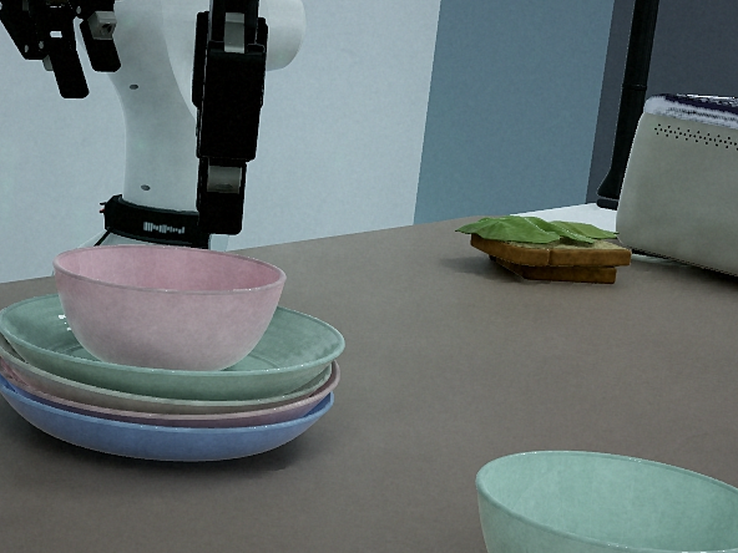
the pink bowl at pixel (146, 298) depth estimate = 86 cm
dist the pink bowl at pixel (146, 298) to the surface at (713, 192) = 94 cm
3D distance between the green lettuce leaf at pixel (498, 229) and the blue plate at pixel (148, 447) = 76 cm
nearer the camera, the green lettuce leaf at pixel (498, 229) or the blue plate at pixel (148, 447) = The blue plate
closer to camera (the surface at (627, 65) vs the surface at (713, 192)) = The surface at (713, 192)
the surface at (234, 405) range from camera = 85 cm
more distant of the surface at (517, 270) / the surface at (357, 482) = The surface at (517, 270)
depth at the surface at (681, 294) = 157 cm
